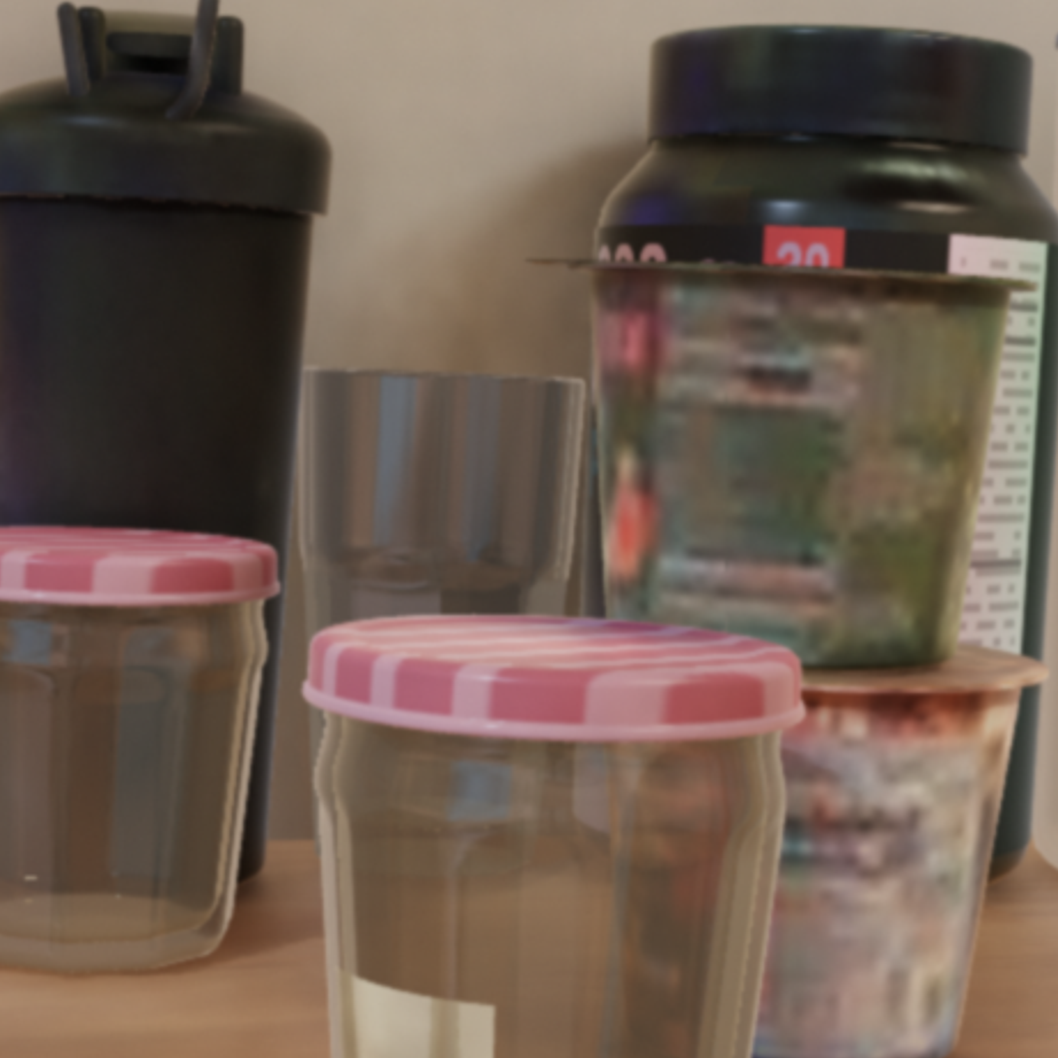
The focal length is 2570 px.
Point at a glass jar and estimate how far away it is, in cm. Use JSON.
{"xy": [76, 726], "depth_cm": 55.8}
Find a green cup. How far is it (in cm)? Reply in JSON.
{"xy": [827, 471], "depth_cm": 49.7}
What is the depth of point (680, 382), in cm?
50.2
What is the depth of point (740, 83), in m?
0.676
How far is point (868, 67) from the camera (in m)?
0.667
